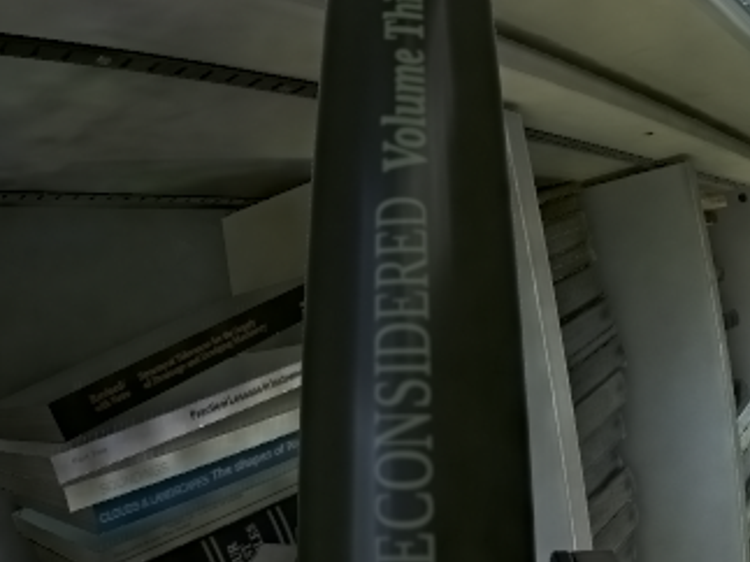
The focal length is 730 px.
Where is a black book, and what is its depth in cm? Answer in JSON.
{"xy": [391, 156], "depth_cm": 8.2}
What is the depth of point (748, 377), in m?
1.02
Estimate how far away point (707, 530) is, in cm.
68.5
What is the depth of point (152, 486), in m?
0.36
